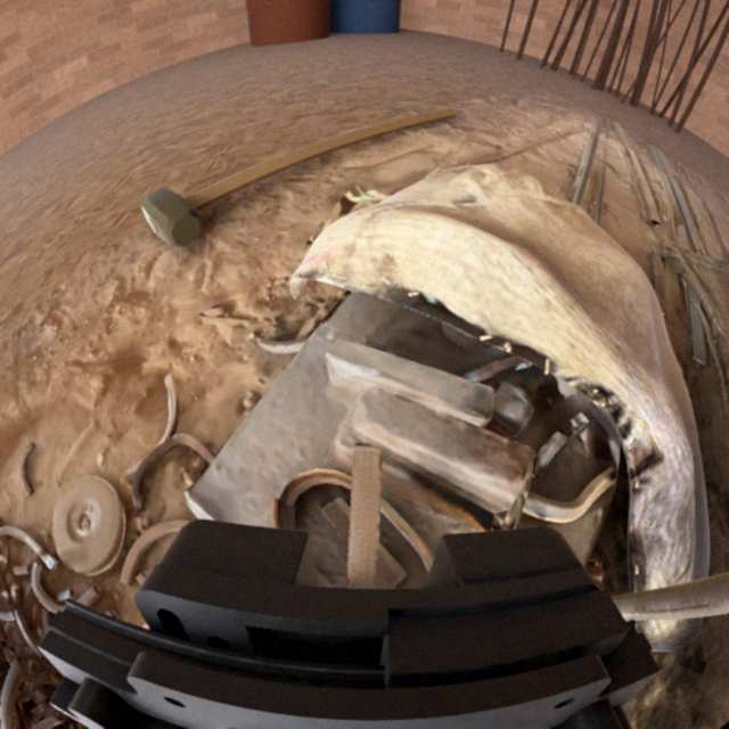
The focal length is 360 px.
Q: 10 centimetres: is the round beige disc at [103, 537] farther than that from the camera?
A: yes
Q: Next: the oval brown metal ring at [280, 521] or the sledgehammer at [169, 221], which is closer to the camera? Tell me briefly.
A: The oval brown metal ring, by the look of it.
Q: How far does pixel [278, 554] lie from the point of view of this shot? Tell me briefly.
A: I'd say 4.2 centimetres.
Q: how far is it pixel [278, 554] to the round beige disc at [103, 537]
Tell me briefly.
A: Approximately 31.7 centimetres.
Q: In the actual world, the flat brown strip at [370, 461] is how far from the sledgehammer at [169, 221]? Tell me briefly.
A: Approximately 40.0 centimetres.
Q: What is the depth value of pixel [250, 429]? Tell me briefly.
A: It's roughly 24.5 centimetres from the lens.
